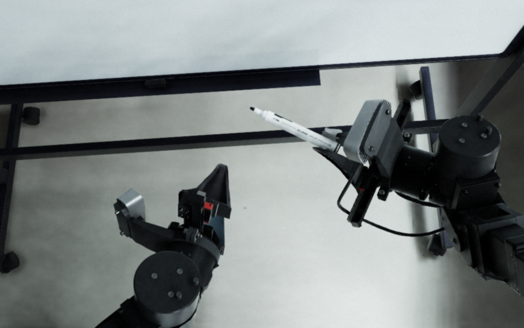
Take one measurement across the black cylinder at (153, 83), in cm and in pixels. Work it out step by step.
Physical size: about 3.9 cm
Opposite edges: (145, 85), (167, 82)
Apparent size = sqrt((167 - 145)^2 + (85 - 82)^2) = 22 px
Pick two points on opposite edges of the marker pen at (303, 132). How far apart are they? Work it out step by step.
Physical size: about 13.0 cm
Opposite edges: (249, 107), (338, 149)
Apparent size = sqrt((338 - 249)^2 + (149 - 107)^2) = 98 px
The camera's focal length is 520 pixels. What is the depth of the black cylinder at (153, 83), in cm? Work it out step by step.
Distance = focal length * physical size / apparent size = 520 * 3.9 / 22 = 92.2 cm
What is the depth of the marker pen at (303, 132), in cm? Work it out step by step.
Distance = focal length * physical size / apparent size = 520 * 13.0 / 98 = 69.0 cm
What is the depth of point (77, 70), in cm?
89.0
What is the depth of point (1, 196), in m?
1.493
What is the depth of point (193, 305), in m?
0.479
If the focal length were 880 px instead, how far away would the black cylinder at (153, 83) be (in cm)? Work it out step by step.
Distance = focal length * physical size / apparent size = 880 * 3.9 / 22 = 156.0 cm
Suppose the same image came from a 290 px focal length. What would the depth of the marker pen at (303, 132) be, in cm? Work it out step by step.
Distance = focal length * physical size / apparent size = 290 * 13.0 / 98 = 38.5 cm
